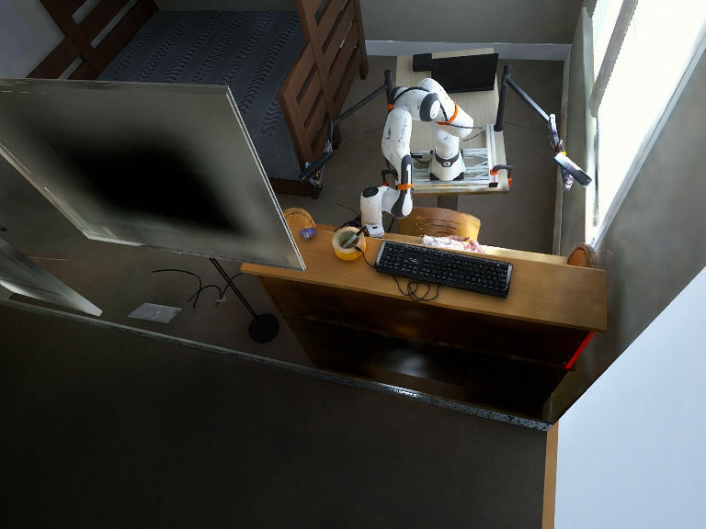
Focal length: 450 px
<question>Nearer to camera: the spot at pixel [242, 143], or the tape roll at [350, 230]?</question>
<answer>the spot at pixel [242, 143]</answer>
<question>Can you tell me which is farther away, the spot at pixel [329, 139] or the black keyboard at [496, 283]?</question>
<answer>the spot at pixel [329, 139]</answer>
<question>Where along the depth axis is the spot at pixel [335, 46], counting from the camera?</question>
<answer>about 10.6 feet</answer>
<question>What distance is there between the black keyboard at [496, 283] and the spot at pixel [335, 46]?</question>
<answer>about 8.1 feet</answer>
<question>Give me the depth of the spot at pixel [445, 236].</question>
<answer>about 7.4 feet</answer>
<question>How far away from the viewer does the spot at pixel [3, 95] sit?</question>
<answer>about 3.8 feet</answer>
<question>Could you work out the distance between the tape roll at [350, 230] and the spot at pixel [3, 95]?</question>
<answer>about 3.5 feet</answer>
